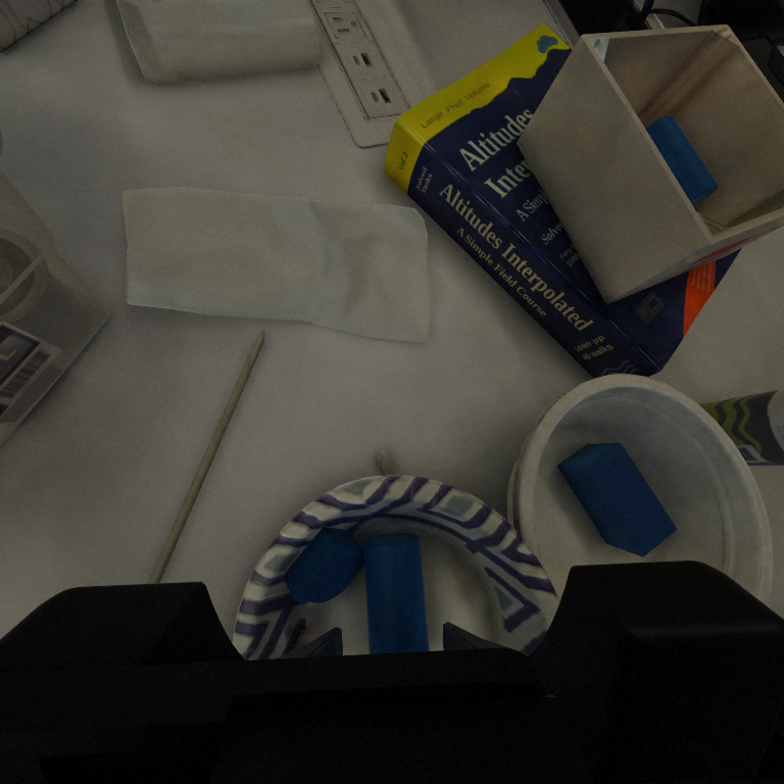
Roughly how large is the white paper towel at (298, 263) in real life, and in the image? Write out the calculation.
Physical size ≈ 18.2 cm
Edges: (127, 248), (426, 275)
Apparent size = √((426 - 127)² + (275 - 248)²) = 300 px
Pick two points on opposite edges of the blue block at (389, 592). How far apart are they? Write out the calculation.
Physical size ≈ 2.8 cm
Edges: (366, 594), (424, 591)
Apparent size = √((424 - 366)² + (594 - 591)²) = 58 px
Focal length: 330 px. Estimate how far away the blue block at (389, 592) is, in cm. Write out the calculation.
Depth = focal length · physical size / apparent size = 330 · 2.8 / 58 = 15.9 cm
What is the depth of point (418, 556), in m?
0.165
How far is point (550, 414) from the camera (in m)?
0.172
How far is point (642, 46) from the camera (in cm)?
19.6
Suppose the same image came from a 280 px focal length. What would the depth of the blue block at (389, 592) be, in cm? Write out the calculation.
Depth = focal length · physical size / apparent size = 280 · 2.8 / 58 = 13.5 cm
